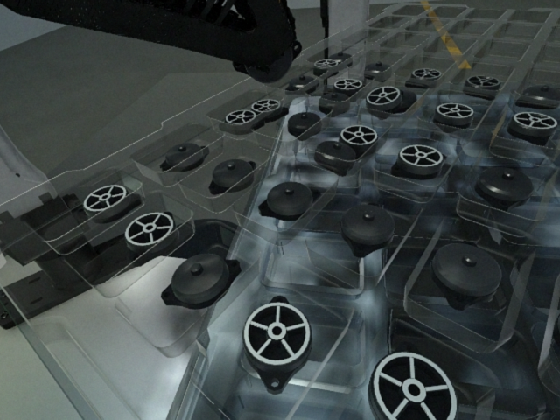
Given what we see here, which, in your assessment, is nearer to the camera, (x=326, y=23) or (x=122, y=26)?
(x=122, y=26)

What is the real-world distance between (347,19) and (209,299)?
1.538 feet

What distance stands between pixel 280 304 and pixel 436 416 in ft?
0.14

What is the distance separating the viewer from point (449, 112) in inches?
6.75

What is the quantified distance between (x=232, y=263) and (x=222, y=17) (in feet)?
0.26

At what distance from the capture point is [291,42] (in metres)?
0.12

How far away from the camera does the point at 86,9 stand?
8.3 cm

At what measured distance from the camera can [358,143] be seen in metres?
0.15

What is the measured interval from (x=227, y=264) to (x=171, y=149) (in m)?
0.08

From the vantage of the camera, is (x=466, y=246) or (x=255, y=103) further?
(x=255, y=103)

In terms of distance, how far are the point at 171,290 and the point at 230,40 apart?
0.274 ft

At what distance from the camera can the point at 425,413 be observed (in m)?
0.07

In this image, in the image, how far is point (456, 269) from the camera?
0.321ft

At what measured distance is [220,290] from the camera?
10.1cm

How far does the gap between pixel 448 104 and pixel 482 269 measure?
0.12 meters

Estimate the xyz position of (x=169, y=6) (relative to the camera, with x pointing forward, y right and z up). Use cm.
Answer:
(9.6, -3.3, 6.0)

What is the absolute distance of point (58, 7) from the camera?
80 mm

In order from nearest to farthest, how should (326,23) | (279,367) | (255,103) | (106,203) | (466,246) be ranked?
(279,367)
(466,246)
(106,203)
(255,103)
(326,23)

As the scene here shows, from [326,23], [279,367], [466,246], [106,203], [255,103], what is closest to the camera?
[279,367]

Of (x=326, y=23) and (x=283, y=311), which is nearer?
(x=283, y=311)

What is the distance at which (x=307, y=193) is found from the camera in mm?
130

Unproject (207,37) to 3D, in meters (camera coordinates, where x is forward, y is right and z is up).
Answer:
(0.103, -0.023, 0.055)

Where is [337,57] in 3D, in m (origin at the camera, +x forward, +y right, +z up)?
(0.250, 0.044, 0.116)
